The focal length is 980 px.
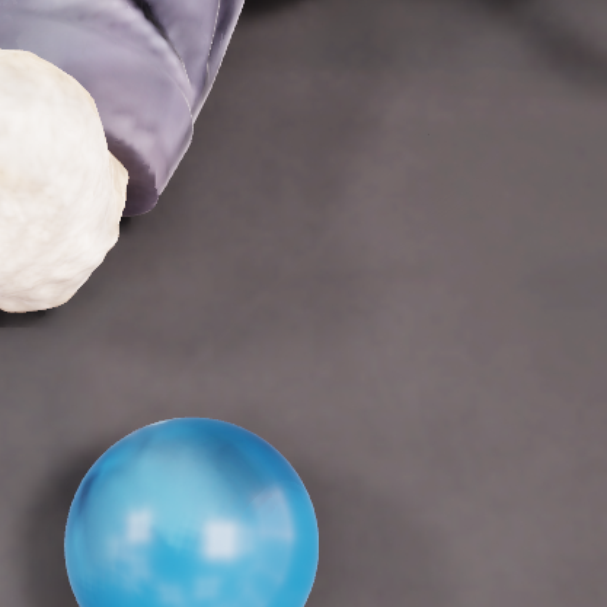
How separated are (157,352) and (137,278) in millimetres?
25

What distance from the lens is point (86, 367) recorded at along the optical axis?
0.927ft

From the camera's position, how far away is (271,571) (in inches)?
8.44

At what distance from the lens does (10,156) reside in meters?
0.21

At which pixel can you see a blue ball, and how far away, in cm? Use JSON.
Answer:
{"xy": [204, 520], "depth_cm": 21.0}

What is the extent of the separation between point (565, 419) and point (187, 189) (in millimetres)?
132

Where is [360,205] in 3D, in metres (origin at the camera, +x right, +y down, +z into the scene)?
(0.017, -0.030, 0.311)

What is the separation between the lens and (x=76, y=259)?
0.815ft

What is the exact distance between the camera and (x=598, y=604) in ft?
0.89

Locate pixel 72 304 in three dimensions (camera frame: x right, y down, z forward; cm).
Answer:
(-7.0, 0.0, 29.0)

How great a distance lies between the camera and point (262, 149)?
1.034 ft

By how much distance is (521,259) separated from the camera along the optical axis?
308 millimetres

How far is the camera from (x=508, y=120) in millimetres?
327
